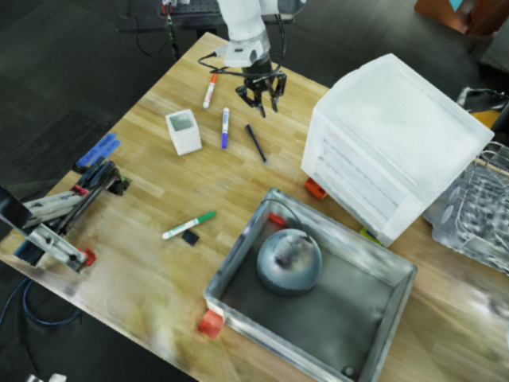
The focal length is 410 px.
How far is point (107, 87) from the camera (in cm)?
215.1
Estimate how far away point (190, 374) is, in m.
0.879
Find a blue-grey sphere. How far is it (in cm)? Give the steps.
Pixel: (280, 265)
Edge pixels: (261, 246), (319, 250)
Apparent size = √((319 − 261)² + (250 − 246)²) = 58 px
Real size ≈ 13.7 cm
Depth = focal length × real size / apparent size = 410 × 13.7 / 58 = 96.8 cm
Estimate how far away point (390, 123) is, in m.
0.890
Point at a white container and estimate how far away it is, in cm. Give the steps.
Pixel: (188, 141)
Edge pixels: (178, 111), (190, 151)
Apparent size = √((190 − 178)² + (151 − 111)²) = 42 px
Real size ≈ 11.5 cm
Depth = focal length × real size / apparent size = 410 × 11.5 / 42 = 112.3 cm
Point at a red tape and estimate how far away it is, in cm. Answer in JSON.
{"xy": [213, 328], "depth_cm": 92.8}
